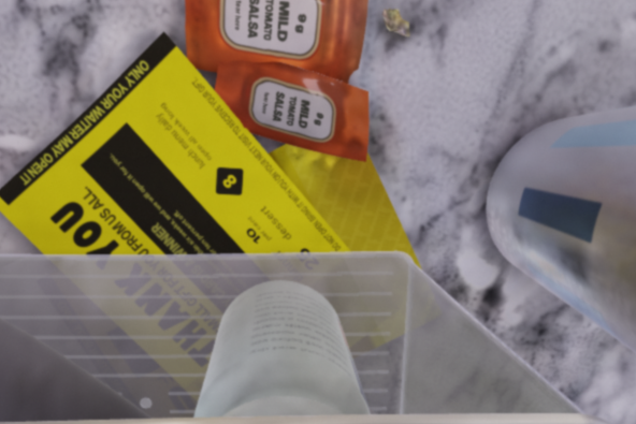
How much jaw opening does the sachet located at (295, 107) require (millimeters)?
approx. 30 millimeters
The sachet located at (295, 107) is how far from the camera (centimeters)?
approx. 18.5 centimeters
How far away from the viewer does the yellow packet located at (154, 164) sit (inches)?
approx. 7.7 inches
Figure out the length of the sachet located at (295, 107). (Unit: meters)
approx. 0.064 meters
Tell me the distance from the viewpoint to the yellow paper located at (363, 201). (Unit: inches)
approx. 7.9 inches
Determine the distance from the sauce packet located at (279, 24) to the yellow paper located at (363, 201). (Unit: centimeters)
approx. 7.8 centimeters
